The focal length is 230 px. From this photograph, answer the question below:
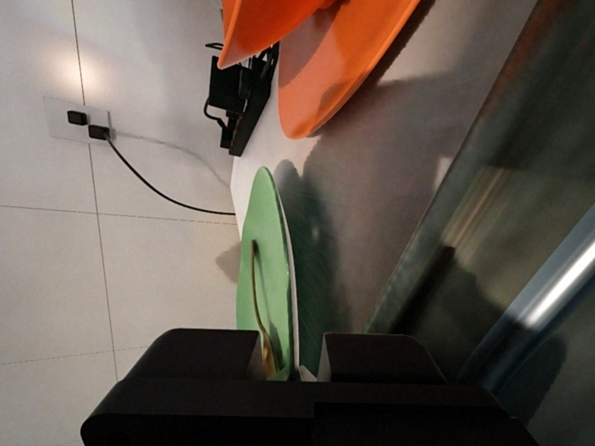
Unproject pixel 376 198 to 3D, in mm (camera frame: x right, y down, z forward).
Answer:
(41, -13, 115)

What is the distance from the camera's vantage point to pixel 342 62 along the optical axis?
0.440 ft

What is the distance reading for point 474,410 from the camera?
3.1 cm

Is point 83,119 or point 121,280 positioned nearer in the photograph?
point 83,119

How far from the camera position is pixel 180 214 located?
30.60 inches

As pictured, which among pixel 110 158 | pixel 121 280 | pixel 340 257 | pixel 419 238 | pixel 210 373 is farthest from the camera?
pixel 121 280

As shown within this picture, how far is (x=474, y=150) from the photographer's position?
0.070 m

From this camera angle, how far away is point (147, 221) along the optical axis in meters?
0.755

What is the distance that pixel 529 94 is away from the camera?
0.059m

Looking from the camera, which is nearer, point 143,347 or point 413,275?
point 413,275

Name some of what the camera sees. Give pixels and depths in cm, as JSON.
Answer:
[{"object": "black power strip", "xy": [245, 109], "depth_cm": 38.0}, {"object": "spoon", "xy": [270, 372], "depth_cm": 19.0}]

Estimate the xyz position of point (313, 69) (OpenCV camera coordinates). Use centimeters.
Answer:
(1.3, -11.7, 17.5)

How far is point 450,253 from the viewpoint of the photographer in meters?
0.076

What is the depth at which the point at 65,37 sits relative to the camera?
1.723 feet

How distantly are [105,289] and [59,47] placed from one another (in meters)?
0.700

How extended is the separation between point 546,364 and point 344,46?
6.76 inches

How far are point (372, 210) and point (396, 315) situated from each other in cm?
5.1

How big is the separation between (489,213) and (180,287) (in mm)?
1019
